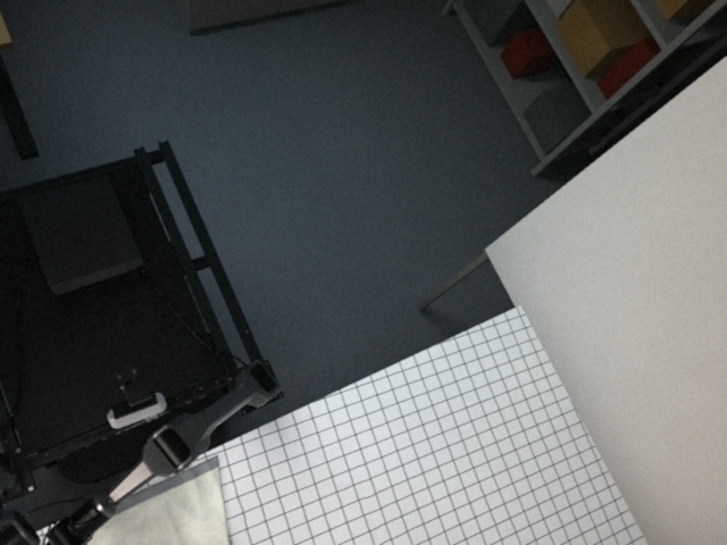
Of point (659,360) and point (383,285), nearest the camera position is point (659,360).
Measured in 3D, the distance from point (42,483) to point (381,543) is 4.1 feet.
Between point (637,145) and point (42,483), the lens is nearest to point (637,145).
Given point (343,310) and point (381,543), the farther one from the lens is point (343,310).
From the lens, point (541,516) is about 5.6 feet away.
